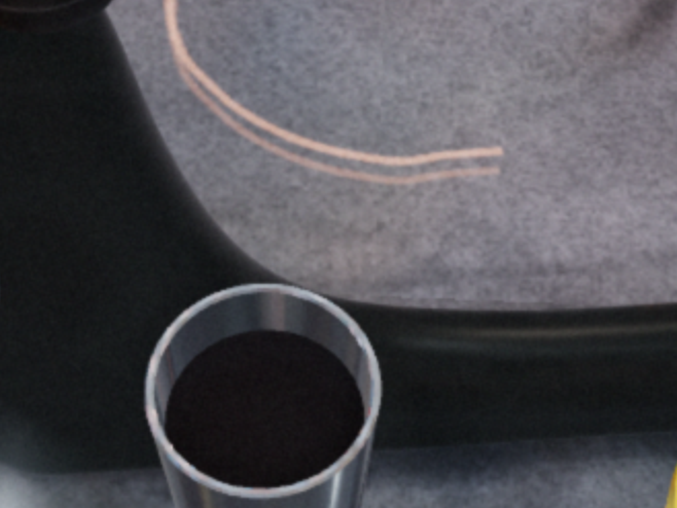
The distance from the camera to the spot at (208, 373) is 51.3 centimetres.
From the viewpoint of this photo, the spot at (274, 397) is 51.0 centimetres away.
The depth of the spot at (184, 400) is 50.9 centimetres.
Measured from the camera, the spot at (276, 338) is 51.9 centimetres away.
